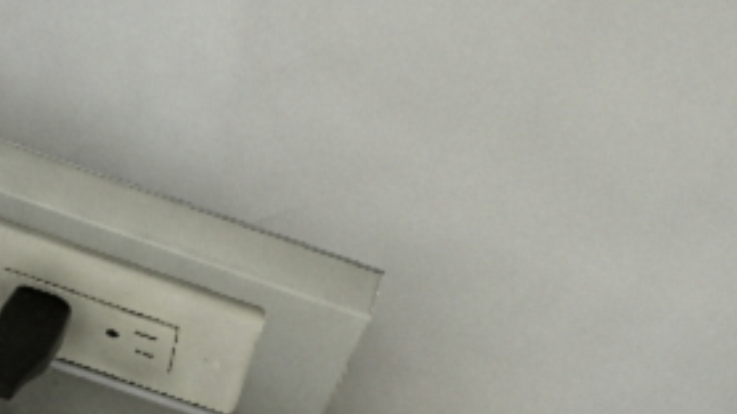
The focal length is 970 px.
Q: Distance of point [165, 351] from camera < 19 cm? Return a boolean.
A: false
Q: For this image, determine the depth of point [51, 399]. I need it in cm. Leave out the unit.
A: 39.3
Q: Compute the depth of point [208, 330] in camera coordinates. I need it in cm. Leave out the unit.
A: 35.1
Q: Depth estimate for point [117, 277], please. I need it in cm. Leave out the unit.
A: 34.0
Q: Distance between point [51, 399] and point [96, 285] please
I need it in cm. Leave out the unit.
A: 7.6
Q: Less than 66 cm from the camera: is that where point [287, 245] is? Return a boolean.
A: true
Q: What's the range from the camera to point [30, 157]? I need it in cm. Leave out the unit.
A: 34.0
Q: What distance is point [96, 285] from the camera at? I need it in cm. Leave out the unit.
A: 34.6
